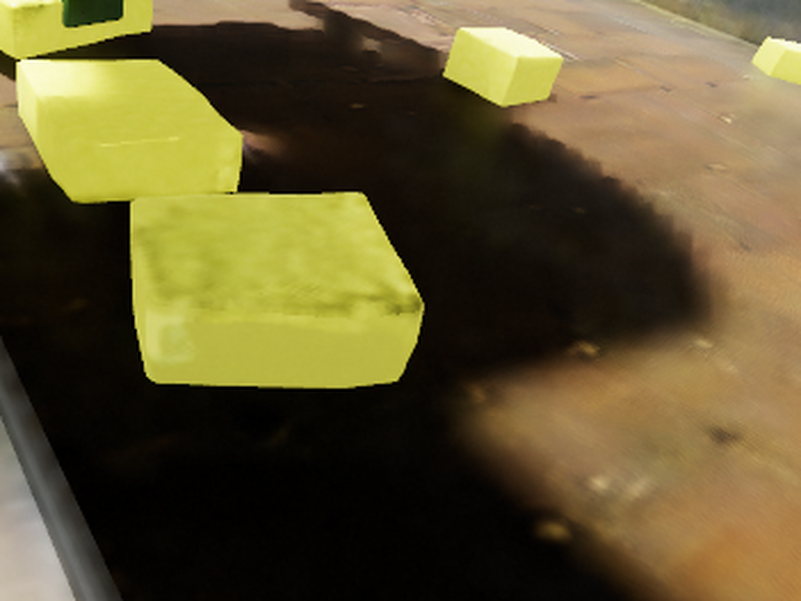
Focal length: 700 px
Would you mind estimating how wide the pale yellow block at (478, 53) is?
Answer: 4.7 centimeters
